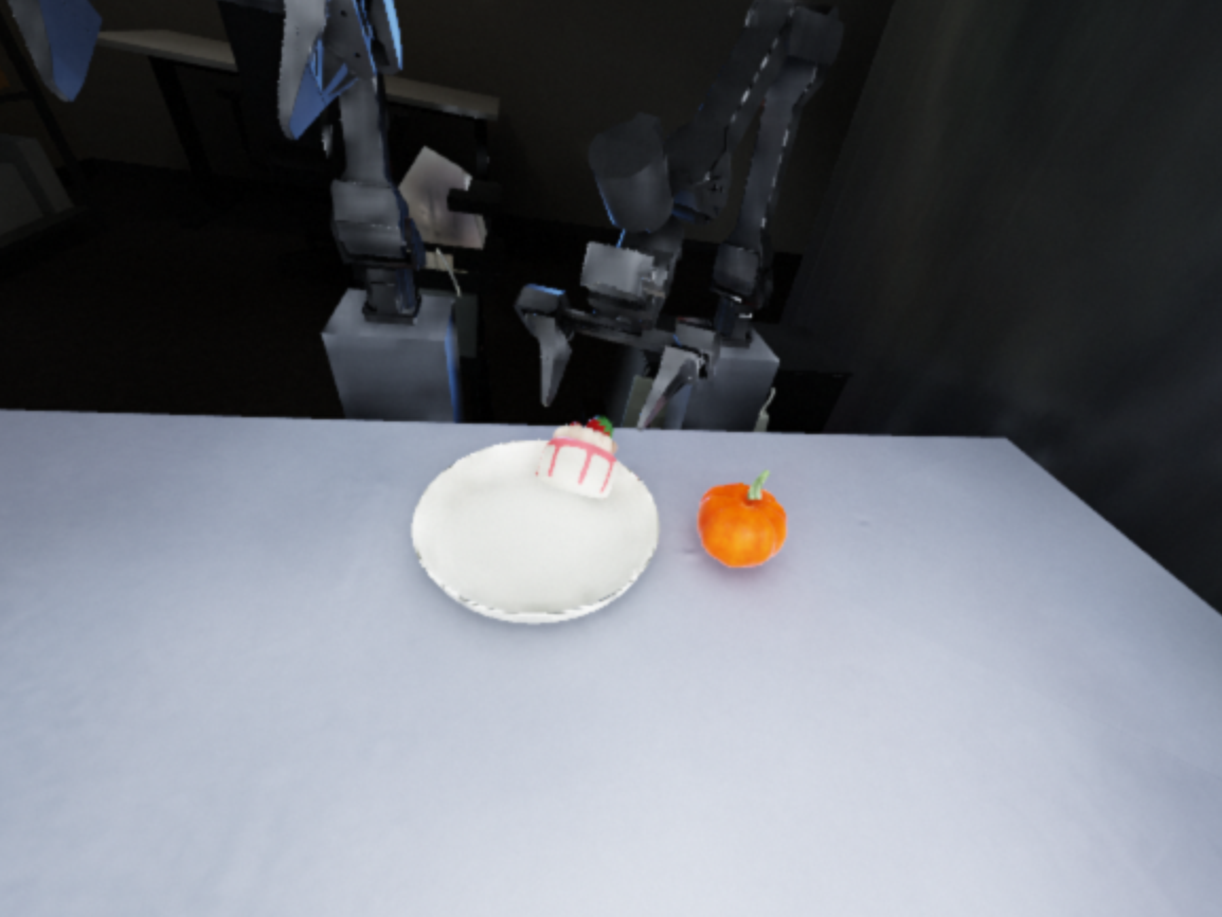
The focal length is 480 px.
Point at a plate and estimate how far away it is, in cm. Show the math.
Pixel: (530, 560)
Opposite edges: (412, 531), (658, 531)
Size in the image = 658 - 412 = 246 px
Real size: about 19.3 cm
Distance from the camera = focal length * real size / size in the image = 480 * 19.3 / 246 = 37.7 cm
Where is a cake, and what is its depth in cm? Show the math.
Pixel: (574, 458)
Opposite edges: (571, 491), (591, 419)
Size in the image = sqrt((591 - 571)^2 + (491 - 419)^2) = 75 px
Real size: about 6.7 cm
Distance from the camera = focal length * real size / size in the image = 480 * 6.7 / 75 = 42.9 cm
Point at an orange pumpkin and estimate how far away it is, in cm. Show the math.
Pixel: (731, 524)
Opposite edges: (698, 537), (784, 510)
Size in the image = sqrt((784 - 698)^2 + (537 - 510)^2) = 90 px
Real size: about 7.8 cm
Distance from the camera = focal length * real size / size in the image = 480 * 7.8 / 90 = 41.6 cm
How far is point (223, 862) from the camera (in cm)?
23.1
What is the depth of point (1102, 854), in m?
0.308
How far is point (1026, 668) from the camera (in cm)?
40.7
